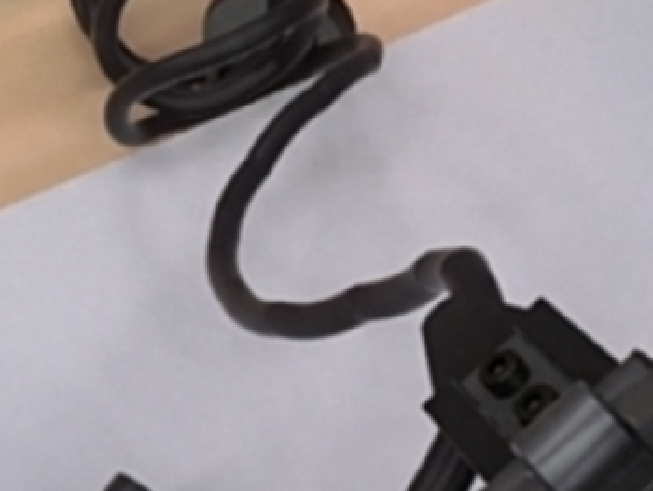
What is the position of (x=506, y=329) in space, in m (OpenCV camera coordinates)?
(0.023, 0.011, 0.217)

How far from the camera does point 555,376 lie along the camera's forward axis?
194 millimetres

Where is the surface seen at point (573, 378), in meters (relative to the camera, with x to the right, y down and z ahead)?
(0.028, 0.015, 0.192)

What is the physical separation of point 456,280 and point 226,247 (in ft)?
0.46

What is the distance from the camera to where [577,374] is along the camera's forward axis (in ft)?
0.63

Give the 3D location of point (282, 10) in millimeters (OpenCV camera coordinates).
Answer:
(-12, -62, 445)

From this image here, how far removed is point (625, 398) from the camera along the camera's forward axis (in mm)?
166

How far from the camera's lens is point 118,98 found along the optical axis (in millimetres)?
454

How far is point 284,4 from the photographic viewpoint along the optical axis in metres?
0.45

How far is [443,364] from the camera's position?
0.733 ft

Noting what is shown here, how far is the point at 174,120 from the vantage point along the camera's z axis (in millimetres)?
501

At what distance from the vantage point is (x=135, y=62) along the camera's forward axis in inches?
19.90

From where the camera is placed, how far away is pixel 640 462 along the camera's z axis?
17.2 cm

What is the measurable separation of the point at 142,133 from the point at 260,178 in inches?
3.50

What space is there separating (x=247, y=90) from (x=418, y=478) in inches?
11.64
